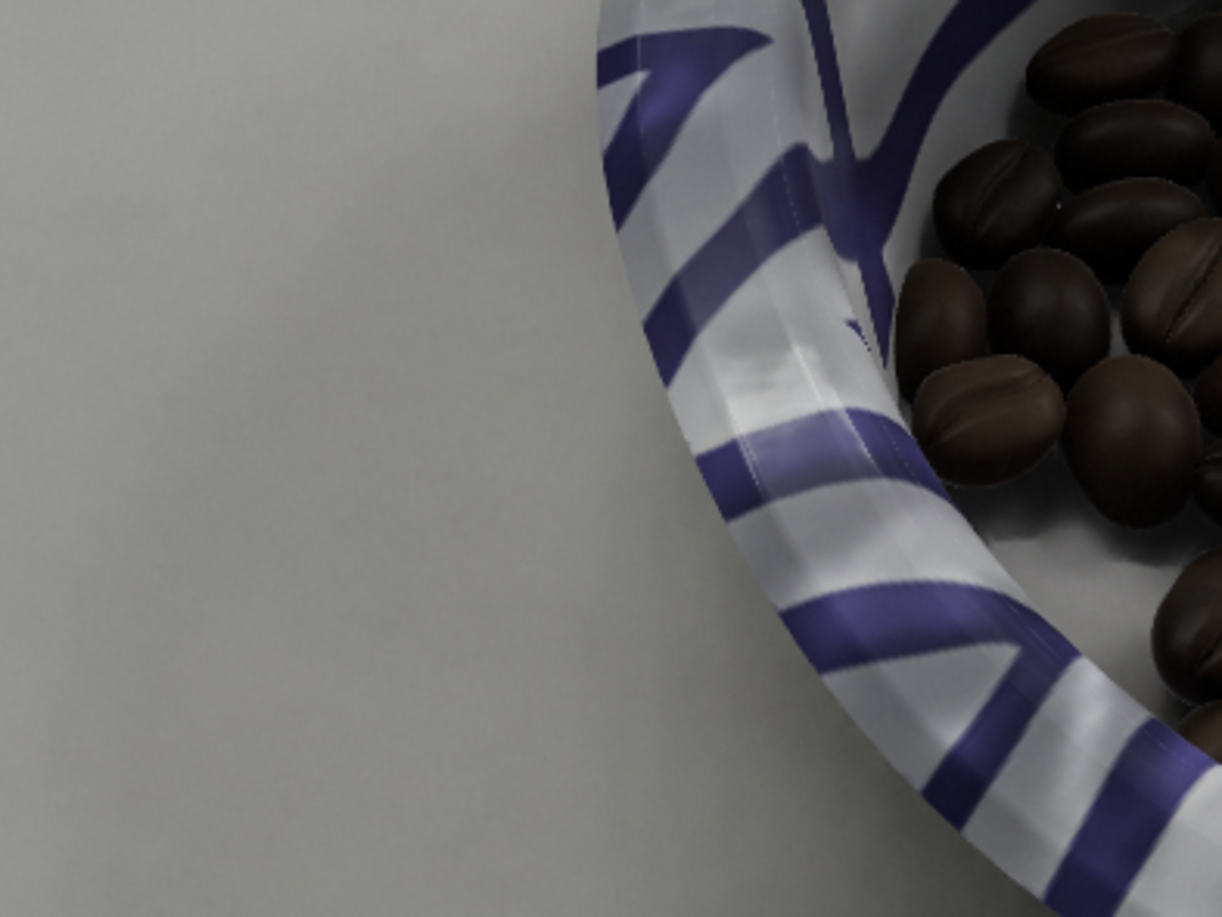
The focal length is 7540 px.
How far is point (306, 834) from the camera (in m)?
0.486
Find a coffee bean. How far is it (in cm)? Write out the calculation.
Pixel: (1092, 51)
Opposite edges: (1026, 81), (1174, 42)
Apparent size = √((1174 - 1026)² + (81 - 42)²) = 153 px
Real size ≈ 1.1 cm
Distance = focal length · real size / apparent size = 7540 · 1.1 / 153 = 54.2 cm
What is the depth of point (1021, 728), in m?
0.445
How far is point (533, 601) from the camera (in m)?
0.498
